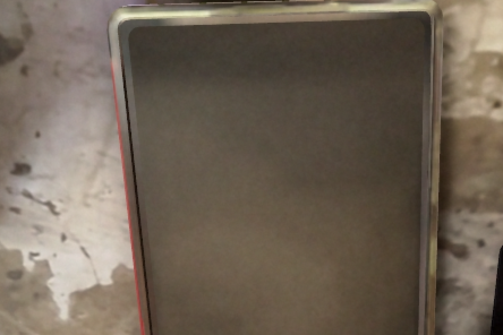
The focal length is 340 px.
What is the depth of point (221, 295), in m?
0.095
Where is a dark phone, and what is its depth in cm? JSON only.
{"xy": [253, 274], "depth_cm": 9.5}
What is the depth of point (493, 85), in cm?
10.0
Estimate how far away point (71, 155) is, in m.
0.107
